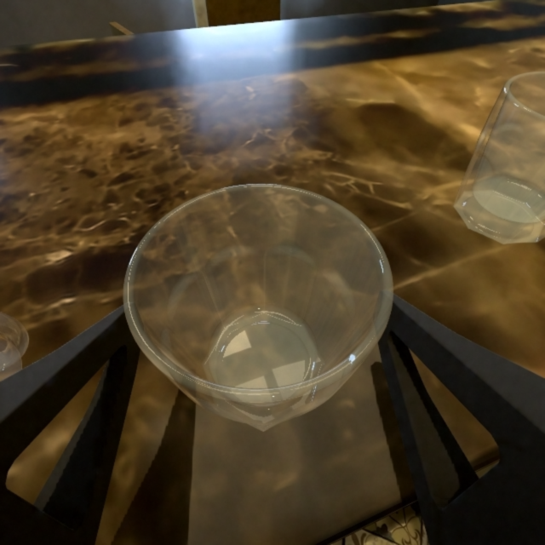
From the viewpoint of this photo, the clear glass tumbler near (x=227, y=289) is 0.15 metres away.
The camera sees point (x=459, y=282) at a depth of 0.19 metres.
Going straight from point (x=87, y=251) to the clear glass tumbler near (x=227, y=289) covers 0.12 metres.
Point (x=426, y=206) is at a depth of 0.23 metres.
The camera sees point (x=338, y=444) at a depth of 0.14 metres.
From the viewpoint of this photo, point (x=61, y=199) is 0.24 metres away.
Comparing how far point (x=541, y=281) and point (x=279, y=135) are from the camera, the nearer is point (x=541, y=281).
